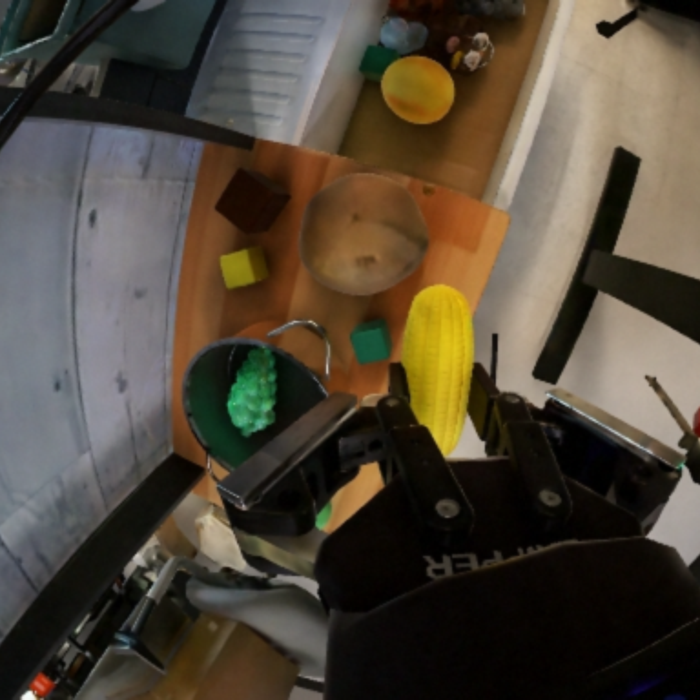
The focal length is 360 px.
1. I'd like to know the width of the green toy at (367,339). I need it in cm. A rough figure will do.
Around 3 centimeters, I'd say.
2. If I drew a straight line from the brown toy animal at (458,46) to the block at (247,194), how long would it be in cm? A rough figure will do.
My estimate is 22 centimeters.
